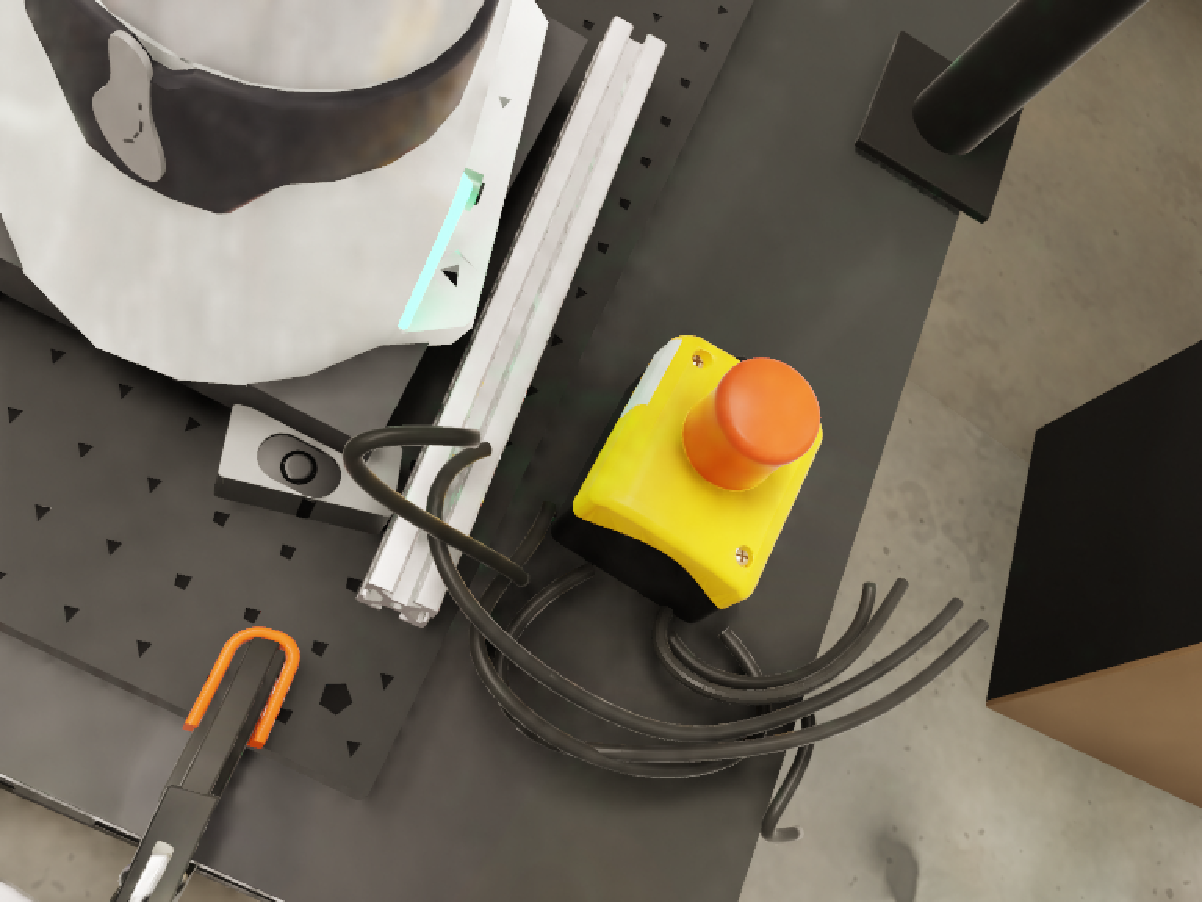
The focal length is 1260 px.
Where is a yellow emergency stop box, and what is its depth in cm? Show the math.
Position in the image: (737, 439)
Endpoints: (701, 477), (802, 376)
Apparent size = sqrt((802 - 701)^2 + (477 - 376)^2) = 143 px
True size ≈ 5.0 cm
Depth = focal length * true size / apparent size = 1260 * 5.0 / 143 = 44.1 cm
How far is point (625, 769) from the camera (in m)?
0.434
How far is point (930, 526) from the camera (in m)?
1.657
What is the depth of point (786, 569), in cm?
51.7
